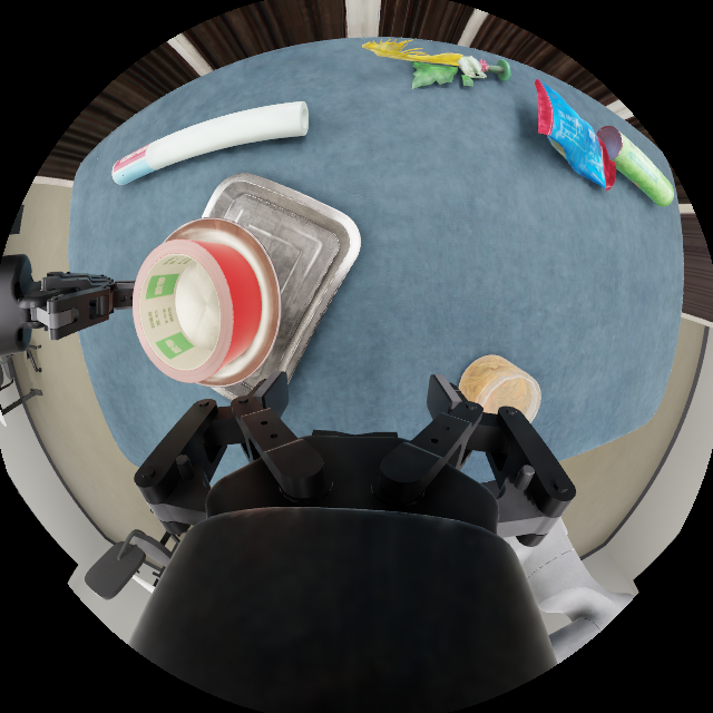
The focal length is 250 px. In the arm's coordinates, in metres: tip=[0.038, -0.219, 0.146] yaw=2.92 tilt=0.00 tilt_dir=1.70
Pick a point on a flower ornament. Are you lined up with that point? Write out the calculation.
Flower ornament: pixel (420, 78)
Where the gripper would land: (360, 333)
Error right in the picture ≈ 0.072 m
Error up in the picture ≈ 0.342 m
Picture right, in the arm's axes = (cos(yaw), sin(yaw)) = (cos(2.92), sin(2.92)) = (-0.976, 0.220)
Picture up, in the arm's axes = (-sin(yaw), cos(yaw)) = (-0.220, -0.976)
Move = error right × picture right + error up × picture up = 0.072 × (-0.976, 0.220) + 0.342 × (-0.220, -0.976) = (-0.146, -0.318) m
Target = tip + move = (0.038, -0.219) + (-0.146, -0.318) = (-0.108, -0.537) m
Length of the move = √((-0.146)² + (-0.318)²) = 0.350 m
Lined up (within 0.02 m)? 0.350 ≥ 0.02, so no
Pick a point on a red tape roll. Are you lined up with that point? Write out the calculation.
Red tape roll: pixel (154, 324)
Where the gripper would land: (360, 333)
Error right in the picture ≈ -0.161 m
Error up in the picture ≈ 0.038 m
Picture right, in the arm's axes = (cos(yaw), sin(yaw)) = (cos(2.92), sin(2.92)) = (-0.976, 0.220)
Picture up, in the arm's axes = (-sin(yaw), cos(yaw)) = (-0.220, -0.976)
Move = error right × picture right + error up × picture up = -0.161 × (-0.976, 0.220) + 0.038 × (-0.220, -0.976) = (0.149, -0.073) m
Target = tip + move = (0.038, -0.219) + (0.149, -0.073) = (0.187, -0.292) m
Length of the move = √(0.149² + (-0.073)²) = 0.166 m
Lined up (within 0.02 m)? 0.166 ≥ 0.02, so no
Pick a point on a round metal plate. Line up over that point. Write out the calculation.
Round metal plate: pixel (241, 373)
Where the gripper would land: (360, 333)
Error right in the picture ≈ -0.097 m
Error up in the picture ≈ -0.011 m
Picture right, in the arm's axes = (cos(yaw), sin(yaw)) = (cos(2.92), sin(2.92)) = (-0.976, 0.220)
Picture up, in the arm's axes = (-sin(yaw), cos(yaw)) = (-0.220, -0.976)
Move = error right × picture right + error up × picture up = -0.097 × (-0.976, 0.220) + (-0.011) × (-0.220, -0.976) = (0.097, -0.011) m
Target = tip + move = (0.038, -0.219) + (0.097, -0.011) = (0.135, -0.230) m
Length of the move = √(0.097² + (-0.011)²) = 0.098 m
Lined up before the move (within 0.02 m)? 0.098 ≥ 0.02, so no
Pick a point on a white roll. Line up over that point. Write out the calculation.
White roll: pixel (177, 150)
Where the gripper would land: (360, 333)
Error right in the picture ≈ -0.223 m
Error up in the picture ≈ 0.243 m
Picture right, in the arm's axes = (cos(yaw), sin(yaw)) = (cos(2.92), sin(2.92)) = (-0.976, 0.220)
Picture up, in the arm's axes = (-sin(yaw), cos(yaw)) = (-0.220, -0.976)
Move = error right × picture right + error up × picture up = -0.223 × (-0.976, 0.220) + 0.243 × (-0.220, -0.976) = (0.164, -0.286) m
Target = tip + move = (0.038, -0.219) + (0.164, -0.286) = (0.202, -0.505) m
Length of the move = √(0.164² + (-0.286)²) = 0.330 m
Lined up before the move (within 0.02 m)? 0.330 ≥ 0.02, so no
